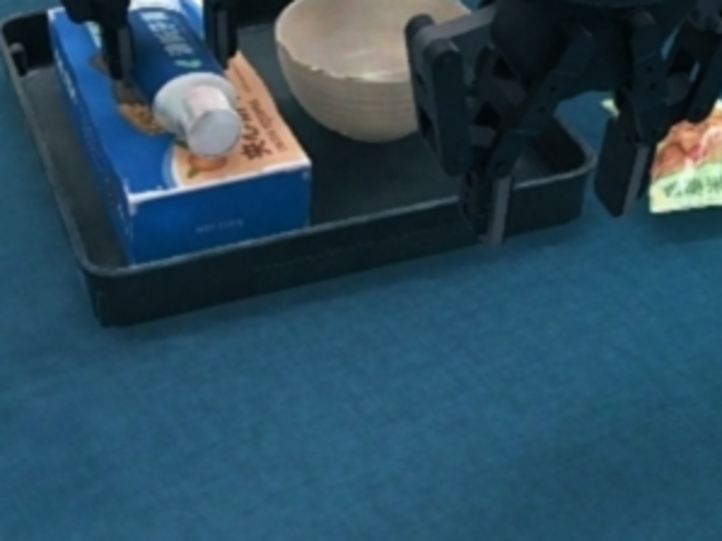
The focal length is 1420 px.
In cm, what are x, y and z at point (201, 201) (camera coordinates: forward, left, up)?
(71.4, 8.0, 3.5)

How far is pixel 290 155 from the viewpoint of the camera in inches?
28.67

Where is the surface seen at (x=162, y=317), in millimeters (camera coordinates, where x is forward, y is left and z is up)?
(709, 99, -24)

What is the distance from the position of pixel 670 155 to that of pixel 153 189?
0.286 m

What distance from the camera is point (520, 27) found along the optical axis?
50.5cm

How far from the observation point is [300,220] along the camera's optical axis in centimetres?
74.5

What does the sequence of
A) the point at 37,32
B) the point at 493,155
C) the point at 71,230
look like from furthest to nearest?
the point at 37,32 > the point at 71,230 > the point at 493,155

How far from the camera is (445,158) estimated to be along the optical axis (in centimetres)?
53.2

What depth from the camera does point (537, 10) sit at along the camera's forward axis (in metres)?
0.503

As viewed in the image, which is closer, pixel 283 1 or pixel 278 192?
pixel 278 192

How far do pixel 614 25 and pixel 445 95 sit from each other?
0.221 feet

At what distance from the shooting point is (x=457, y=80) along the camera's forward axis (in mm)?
509

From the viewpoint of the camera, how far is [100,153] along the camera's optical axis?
757 millimetres

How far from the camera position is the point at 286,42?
83.8 cm

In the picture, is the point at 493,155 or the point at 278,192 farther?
the point at 278,192

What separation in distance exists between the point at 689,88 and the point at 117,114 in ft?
1.052

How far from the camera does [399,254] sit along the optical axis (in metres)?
0.742

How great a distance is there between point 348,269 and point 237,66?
145 millimetres

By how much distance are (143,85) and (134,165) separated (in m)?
0.041

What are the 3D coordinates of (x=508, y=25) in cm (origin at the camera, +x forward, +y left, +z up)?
(50.4, -5.1, 8.6)

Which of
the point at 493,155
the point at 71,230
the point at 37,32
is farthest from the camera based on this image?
the point at 37,32

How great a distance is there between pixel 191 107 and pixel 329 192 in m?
0.123
